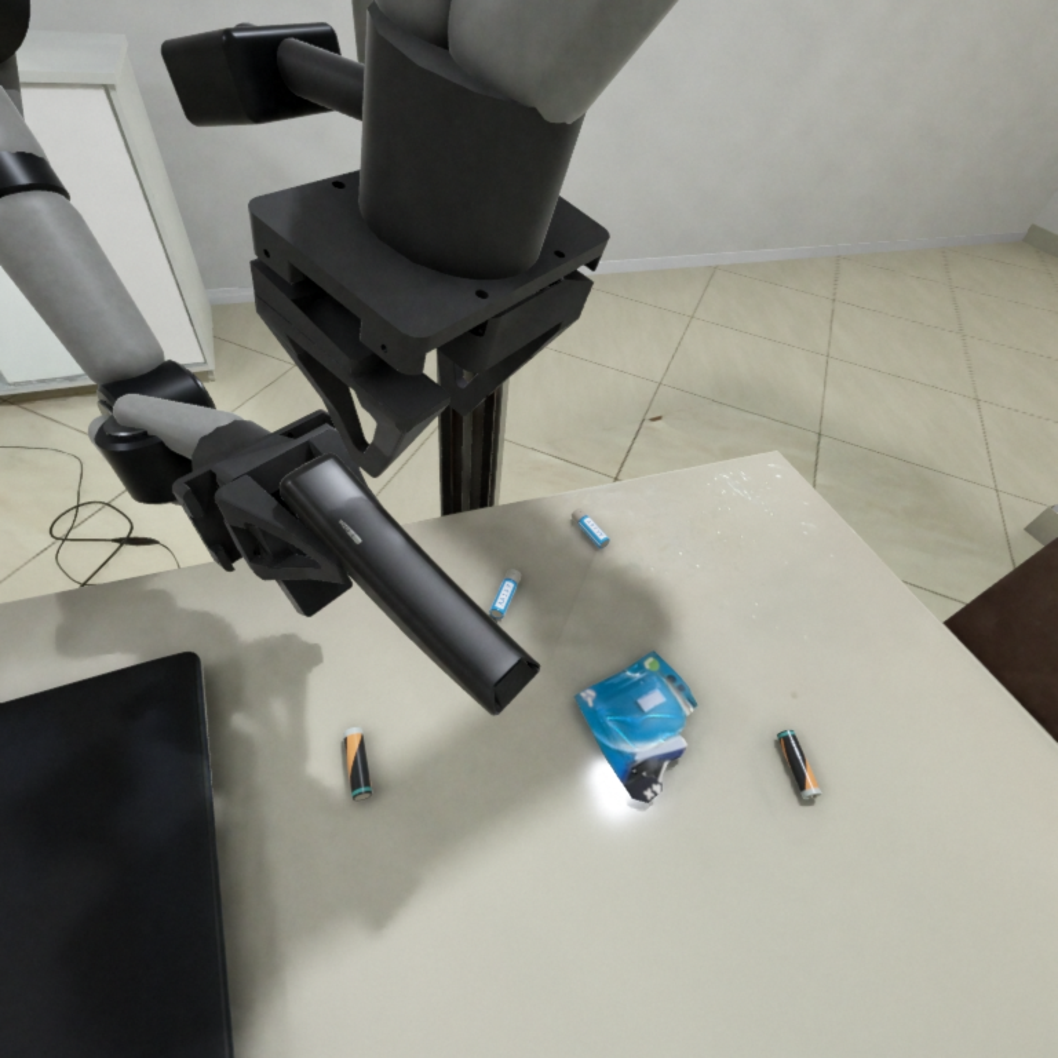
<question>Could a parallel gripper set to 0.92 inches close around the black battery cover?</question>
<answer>No.</answer>
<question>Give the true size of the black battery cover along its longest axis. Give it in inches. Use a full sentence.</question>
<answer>The longest side of the black battery cover is approximately 6 inches.</answer>
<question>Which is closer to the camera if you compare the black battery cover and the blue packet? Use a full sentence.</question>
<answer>The nearer to the camera, of the black battery cover and the blue packet, is the black battery cover.</answer>
